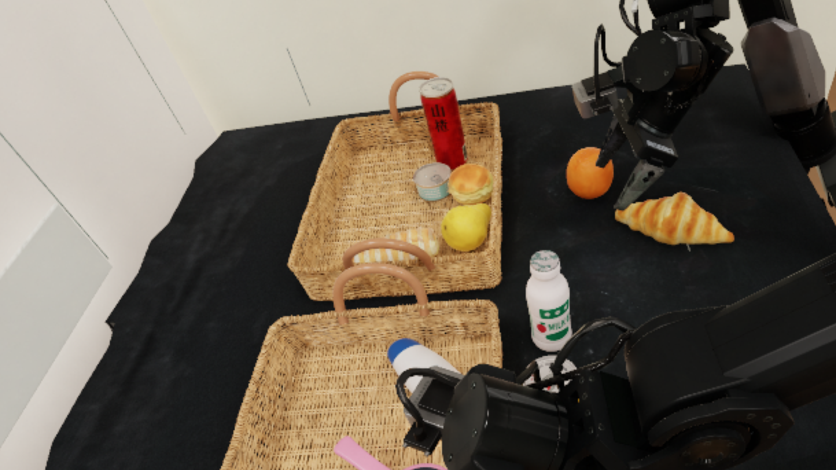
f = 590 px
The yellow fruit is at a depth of 804 millimeters.
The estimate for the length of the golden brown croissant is 138 millimeters.
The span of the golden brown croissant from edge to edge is 70 millimeters.
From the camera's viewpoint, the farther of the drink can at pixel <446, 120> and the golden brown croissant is the drink can.
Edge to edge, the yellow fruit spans 65 millimeters.
